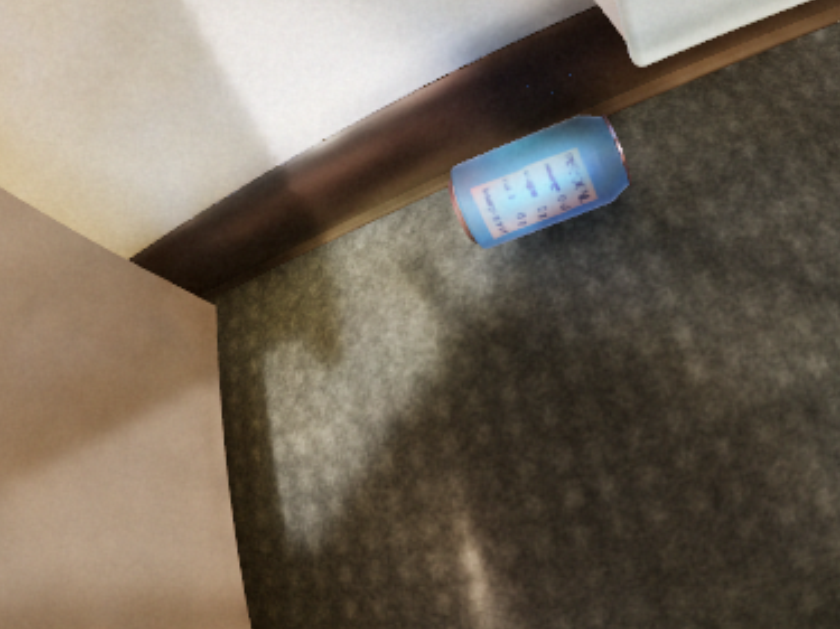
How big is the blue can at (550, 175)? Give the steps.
Physical size ≈ 12.2 cm
Edges: (454, 212), (622, 148)
Size in pixels = √((622 - 454)² + (212 - 148)²) = 180 px
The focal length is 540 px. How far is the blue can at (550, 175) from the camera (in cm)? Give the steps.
Distance from the camera = focal length × physical size / size in pixels = 540 × 12.2 / 180 = 36.6 cm
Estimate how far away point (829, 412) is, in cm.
25.9
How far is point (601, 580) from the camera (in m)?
0.28
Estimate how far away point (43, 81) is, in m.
0.28
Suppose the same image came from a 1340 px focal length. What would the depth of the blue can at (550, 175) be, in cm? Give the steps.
Distance from the camera = focal length × physical size / size in pixels = 1340 × 12.2 / 180 = 90.8 cm
